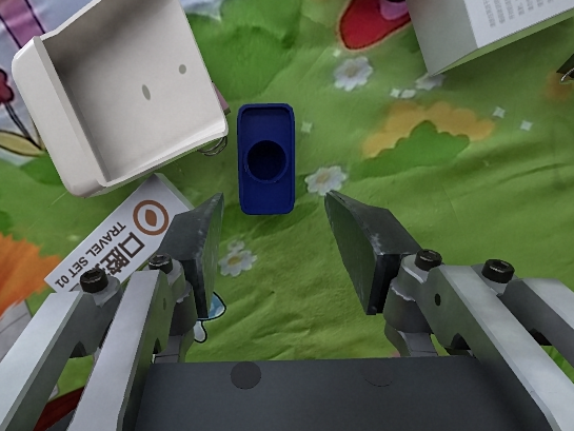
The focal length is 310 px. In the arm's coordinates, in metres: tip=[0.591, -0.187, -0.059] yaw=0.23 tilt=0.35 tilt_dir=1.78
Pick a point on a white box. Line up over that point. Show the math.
White box: pixel (498, 0)
Going straight down, the gripper lands at: (273, 197)
Offset right in the picture ≈ 0.087 m
Offset up in the picture ≈ 0.074 m
Picture right, in the arm's axes = (cos(yaw), sin(yaw)) = (cos(0.23), sin(0.23)) = (0.974, 0.228)
Picture up, in the arm's axes = (-sin(yaw), cos(yaw)) = (-0.228, 0.974)
Move = offset right × picture right + offset up × picture up = 0.087 × (0.974, 0.228) + 0.074 × (-0.228, 0.974) = (0.068, 0.092) m
Target = tip + move = (0.591, -0.187) + (0.068, 0.092) = (0.659, -0.095) m
Distance to move = √(0.068² + 0.092²) = 0.114 m
Lined up before the move (within 0.02 m)? 0.114 ≥ 0.02, so no
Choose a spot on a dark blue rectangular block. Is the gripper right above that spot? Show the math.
Dark blue rectangular block: pixel (255, 158)
Going straight down, the gripper lands at: (273, 197)
Offset right in the picture ≈ -0.008 m
Offset up in the picture ≈ 0.018 m
Picture right, in the arm's axes = (cos(yaw), sin(yaw)) = (cos(0.23), sin(0.23)) = (0.974, 0.228)
Picture up, in the arm's axes = (-sin(yaw), cos(yaw)) = (-0.228, 0.974)
Move = offset right × picture right + offset up × picture up = -0.008 × (0.974, 0.228) + 0.018 × (-0.228, 0.974) = (-0.012, 0.016) m
Target = tip + move = (0.591, -0.187) + (-0.012, 0.016) = (0.579, -0.171) m
Distance to move = √((-0.012)² + 0.016²) = 0.02000 m
Lined up (within 0.02 m)? 0.02000 ≥ 0.02, so no
